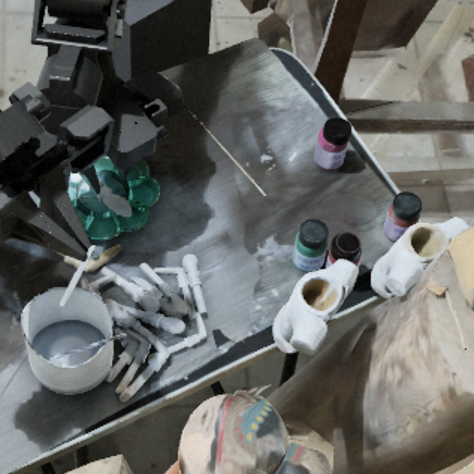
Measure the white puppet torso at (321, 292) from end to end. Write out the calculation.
Physical size ≈ 11.5 cm
Endpoints: (284, 352), (343, 259)
Apparent size = √((343 − 284)² + (352 − 259)²) = 110 px
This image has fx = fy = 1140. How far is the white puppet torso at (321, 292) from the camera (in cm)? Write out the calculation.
Distance = focal length × physical size / apparent size = 1140 × 11.5 / 110 = 119.2 cm
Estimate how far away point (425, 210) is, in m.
2.184
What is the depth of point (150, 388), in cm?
115.3
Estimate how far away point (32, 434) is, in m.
1.110
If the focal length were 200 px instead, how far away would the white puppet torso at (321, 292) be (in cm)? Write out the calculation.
Distance = focal length × physical size / apparent size = 200 × 11.5 / 110 = 20.9 cm
